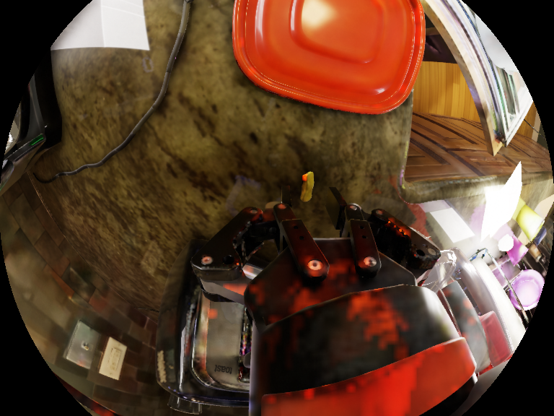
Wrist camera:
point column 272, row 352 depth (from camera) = 40 millimeters
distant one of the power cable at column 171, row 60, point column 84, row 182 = Point column 84, row 182
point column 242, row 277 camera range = 84 millimeters
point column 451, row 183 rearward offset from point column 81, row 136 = 58 millimeters
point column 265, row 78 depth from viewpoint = 123 millimeters
